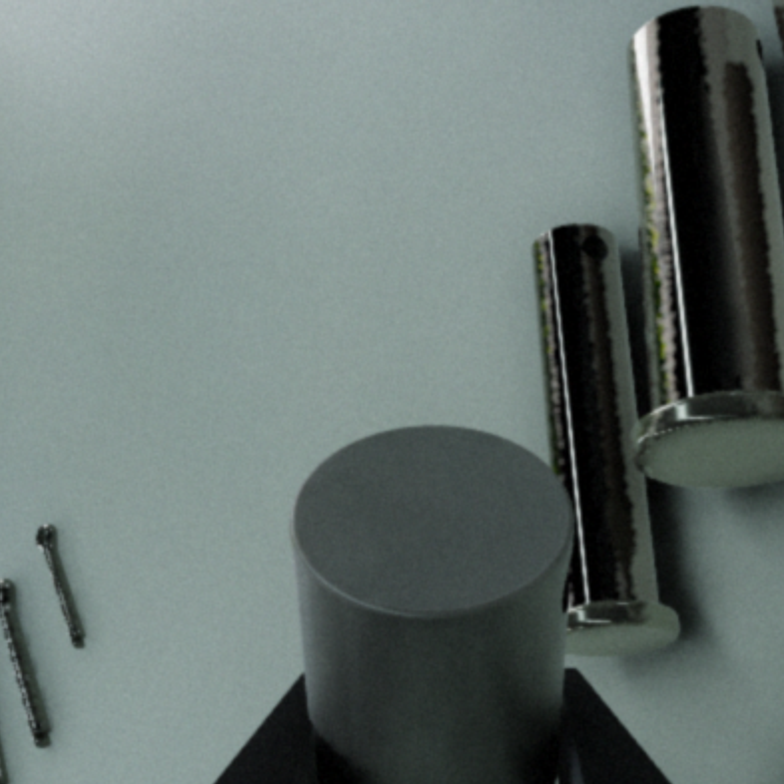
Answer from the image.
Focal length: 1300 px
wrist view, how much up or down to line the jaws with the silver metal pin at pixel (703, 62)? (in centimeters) Up 4.0 centimetres
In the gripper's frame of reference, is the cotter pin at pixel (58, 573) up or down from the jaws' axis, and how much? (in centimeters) Down 9.2 centimetres
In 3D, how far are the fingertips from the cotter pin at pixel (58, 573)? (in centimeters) 22.1 centimetres
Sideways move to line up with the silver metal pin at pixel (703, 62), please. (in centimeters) Right 3.7 centimetres
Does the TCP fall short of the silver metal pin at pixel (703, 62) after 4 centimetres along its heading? Yes
